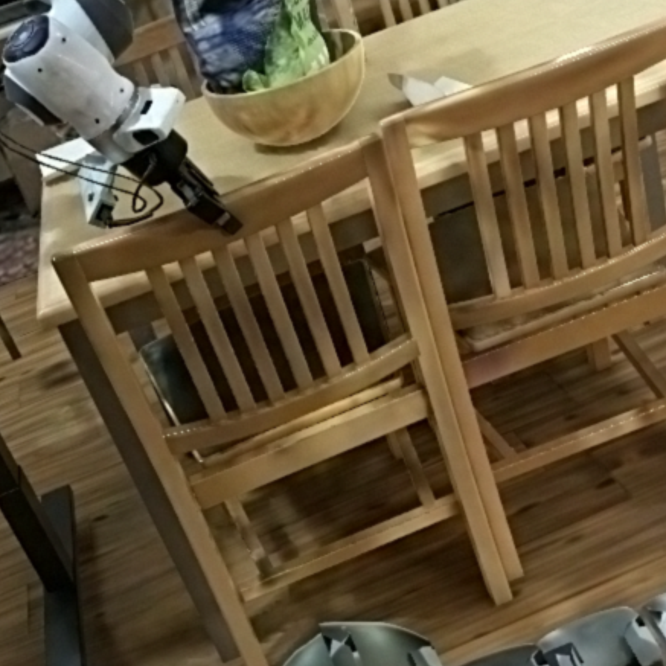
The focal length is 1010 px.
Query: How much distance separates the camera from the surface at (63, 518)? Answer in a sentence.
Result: The depth is 215 centimetres.
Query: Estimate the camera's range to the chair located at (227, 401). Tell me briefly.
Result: Looks like 168 centimetres.
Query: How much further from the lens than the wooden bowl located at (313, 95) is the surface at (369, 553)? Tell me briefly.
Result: Roughly 39 centimetres farther from the camera.
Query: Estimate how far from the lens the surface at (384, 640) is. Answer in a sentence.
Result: I'd estimate 57 centimetres.
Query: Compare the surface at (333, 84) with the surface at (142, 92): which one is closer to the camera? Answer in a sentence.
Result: The closer one is the surface at (142, 92).
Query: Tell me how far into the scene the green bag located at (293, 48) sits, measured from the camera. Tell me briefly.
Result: 162 centimetres.
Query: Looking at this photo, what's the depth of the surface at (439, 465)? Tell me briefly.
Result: Depth: 212 centimetres.
